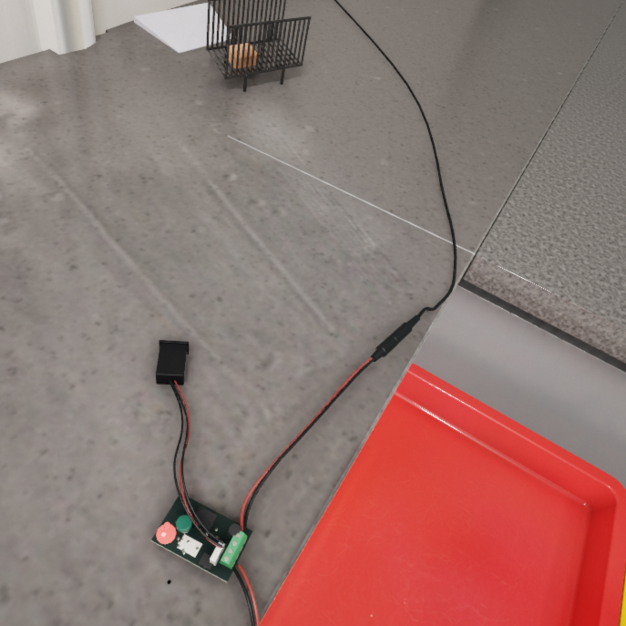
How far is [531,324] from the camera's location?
1.896 ft

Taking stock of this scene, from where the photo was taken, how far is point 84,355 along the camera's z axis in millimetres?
372

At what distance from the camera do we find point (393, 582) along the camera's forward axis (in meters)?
0.40

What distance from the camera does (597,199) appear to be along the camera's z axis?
0.66 m

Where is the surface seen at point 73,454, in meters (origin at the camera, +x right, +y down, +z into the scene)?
(-0.148, 0.087, 0.326)

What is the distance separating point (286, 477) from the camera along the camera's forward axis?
0.34 metres

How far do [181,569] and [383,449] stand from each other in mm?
225

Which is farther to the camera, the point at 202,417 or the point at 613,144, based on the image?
the point at 613,144

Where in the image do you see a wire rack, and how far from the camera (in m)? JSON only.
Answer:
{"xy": [251, 24], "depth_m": 0.608}

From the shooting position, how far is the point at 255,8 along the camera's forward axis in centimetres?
86.0

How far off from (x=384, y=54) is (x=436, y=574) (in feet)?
2.42

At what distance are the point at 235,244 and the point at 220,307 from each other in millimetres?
78

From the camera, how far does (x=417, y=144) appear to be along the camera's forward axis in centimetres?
66.2

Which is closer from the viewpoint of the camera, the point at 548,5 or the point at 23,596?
the point at 23,596

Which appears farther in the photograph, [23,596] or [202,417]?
[202,417]

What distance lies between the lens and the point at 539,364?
60.4 centimetres

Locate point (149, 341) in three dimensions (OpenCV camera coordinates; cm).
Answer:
(-12.1, 2.1, 39.1)

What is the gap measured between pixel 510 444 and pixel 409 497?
0.364 feet

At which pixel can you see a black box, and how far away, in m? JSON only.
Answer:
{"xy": [175, 370], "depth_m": 0.364}
